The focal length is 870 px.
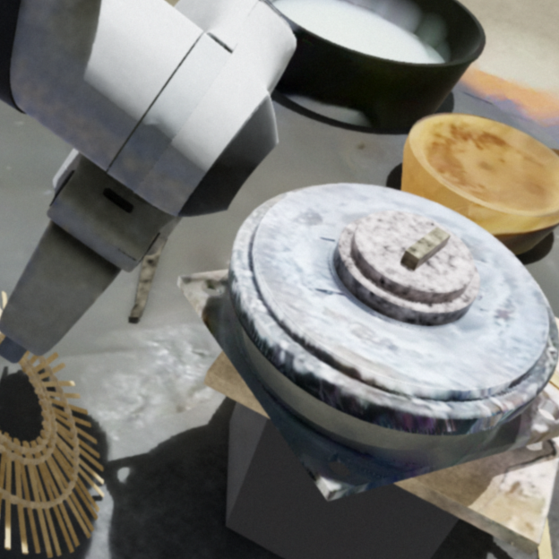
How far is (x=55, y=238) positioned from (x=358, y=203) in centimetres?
23.7

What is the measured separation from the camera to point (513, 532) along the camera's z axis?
58.7 cm

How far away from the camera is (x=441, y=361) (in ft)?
1.788

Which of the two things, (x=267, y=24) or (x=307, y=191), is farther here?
(x=307, y=191)

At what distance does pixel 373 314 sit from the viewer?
0.562 meters

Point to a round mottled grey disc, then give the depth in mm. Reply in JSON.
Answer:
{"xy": [411, 366], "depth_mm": 534}

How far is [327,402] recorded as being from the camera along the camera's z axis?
53.2 cm

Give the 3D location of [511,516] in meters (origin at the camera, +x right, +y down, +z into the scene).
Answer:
(0.159, 0.163, 0.595)

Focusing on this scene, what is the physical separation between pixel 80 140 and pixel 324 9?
42.93 inches

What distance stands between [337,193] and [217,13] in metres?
0.180

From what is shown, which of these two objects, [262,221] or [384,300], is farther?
[262,221]

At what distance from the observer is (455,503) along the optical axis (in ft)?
1.951

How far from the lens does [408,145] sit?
1143mm

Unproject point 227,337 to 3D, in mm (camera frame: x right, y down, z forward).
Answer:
(-37, 41, 613)

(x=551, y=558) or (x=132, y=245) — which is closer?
(x=132, y=245)

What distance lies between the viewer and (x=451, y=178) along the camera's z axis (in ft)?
3.665

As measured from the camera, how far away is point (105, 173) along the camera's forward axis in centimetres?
55.9

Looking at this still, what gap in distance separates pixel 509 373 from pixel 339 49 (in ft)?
2.479
